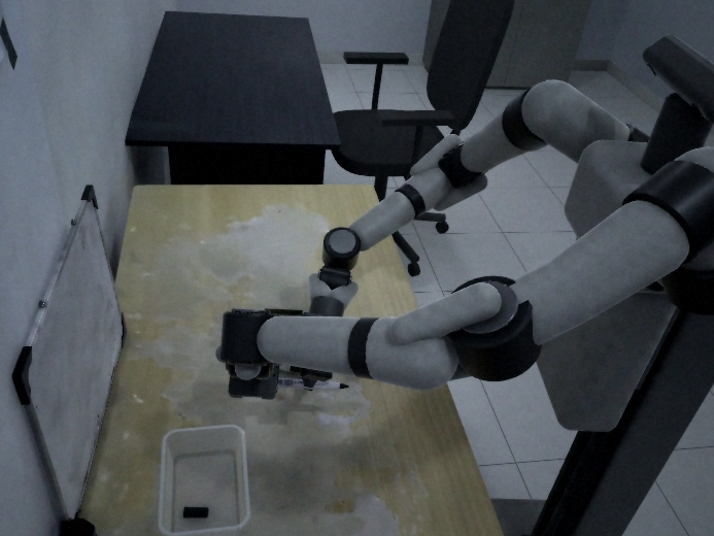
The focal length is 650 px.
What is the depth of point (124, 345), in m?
1.158
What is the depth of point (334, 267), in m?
1.118
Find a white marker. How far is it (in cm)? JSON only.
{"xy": [331, 386], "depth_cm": 99.9}
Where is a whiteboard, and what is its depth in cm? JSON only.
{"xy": [78, 322], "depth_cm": 92.0}
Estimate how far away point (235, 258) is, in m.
1.394
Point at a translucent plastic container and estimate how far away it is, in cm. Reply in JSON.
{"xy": [207, 470], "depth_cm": 96.5}
